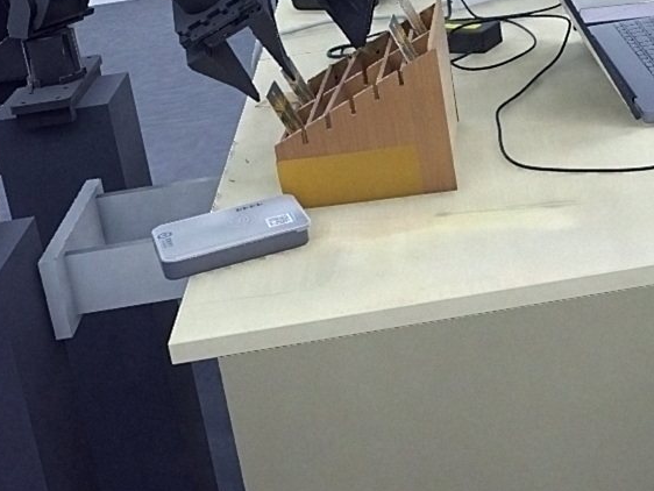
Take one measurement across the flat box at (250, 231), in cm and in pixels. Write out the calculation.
Real span ≈ 12.7 cm
Edge pixels: (157, 255), (308, 217)
Span in pixels = √((308 − 157)² + (255 − 217)²) = 156 px
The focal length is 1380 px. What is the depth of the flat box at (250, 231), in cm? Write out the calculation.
Distance = focal length × real span / span in pixels = 1380 × 12.7 / 156 = 112.3 cm
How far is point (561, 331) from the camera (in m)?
1.049
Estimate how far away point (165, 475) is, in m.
1.762
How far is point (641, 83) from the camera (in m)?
1.427
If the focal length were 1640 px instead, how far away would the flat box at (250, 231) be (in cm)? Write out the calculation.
Distance = focal length × real span / span in pixels = 1640 × 12.7 / 156 = 133.5 cm
